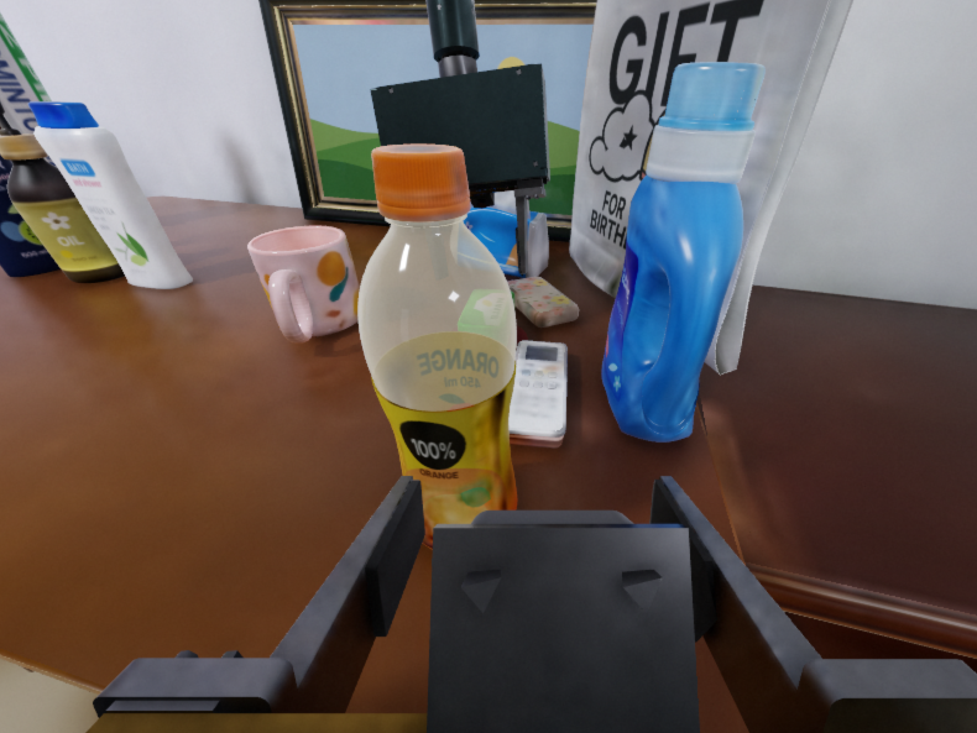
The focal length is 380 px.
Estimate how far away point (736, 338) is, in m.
0.383
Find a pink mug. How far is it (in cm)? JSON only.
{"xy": [312, 279], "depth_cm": 39.2}
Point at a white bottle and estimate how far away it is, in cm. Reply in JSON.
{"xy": [100, 194], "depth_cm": 44.8}
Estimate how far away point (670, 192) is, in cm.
24.4
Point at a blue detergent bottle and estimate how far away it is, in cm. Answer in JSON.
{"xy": [683, 270], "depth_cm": 23.1}
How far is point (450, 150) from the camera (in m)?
0.124
